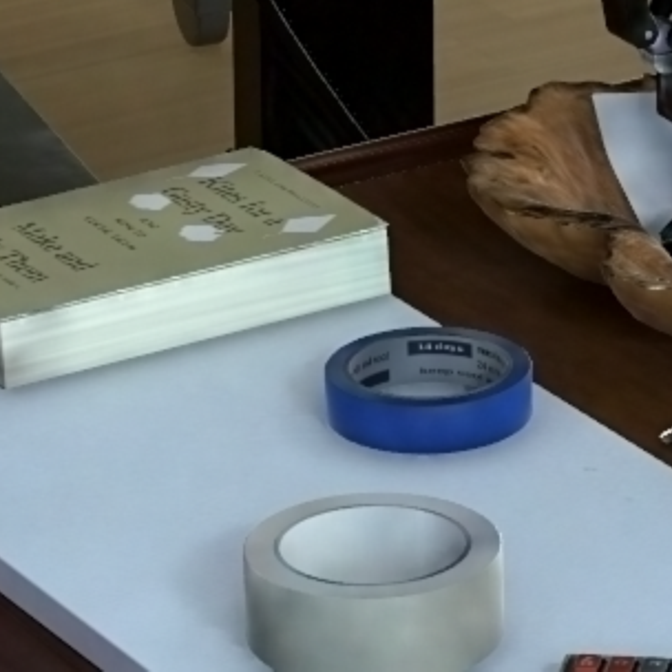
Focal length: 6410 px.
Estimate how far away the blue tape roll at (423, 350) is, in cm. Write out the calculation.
Real span ≈ 9.4 cm
Opposite edges: (325, 391), (532, 391)
Span in the image = 532 - 325 = 207 px
Depth = focal length · real span / span in the image = 6410 · 9.4 / 207 = 291.1 cm
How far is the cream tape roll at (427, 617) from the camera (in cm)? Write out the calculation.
Real span ≈ 10.9 cm
Opposite edges: (243, 582), (503, 582)
Span in the image = 503 - 243 = 260 px
Depth = focal length · real span / span in the image = 6410 · 10.9 / 260 = 268.7 cm
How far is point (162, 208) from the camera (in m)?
3.075
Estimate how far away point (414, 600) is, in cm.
263.9
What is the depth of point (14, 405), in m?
2.943
